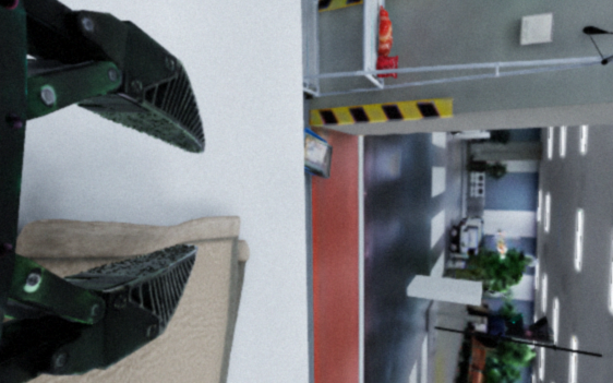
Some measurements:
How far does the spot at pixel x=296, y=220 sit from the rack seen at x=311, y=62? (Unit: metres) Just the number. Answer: 1.722
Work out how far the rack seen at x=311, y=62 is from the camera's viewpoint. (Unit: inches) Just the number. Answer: 76.9
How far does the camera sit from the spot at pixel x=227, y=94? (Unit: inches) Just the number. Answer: 11.6
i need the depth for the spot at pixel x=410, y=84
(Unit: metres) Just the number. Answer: 1.721
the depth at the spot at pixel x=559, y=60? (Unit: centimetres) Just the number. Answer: 127.4
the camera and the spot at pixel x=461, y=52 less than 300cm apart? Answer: Yes
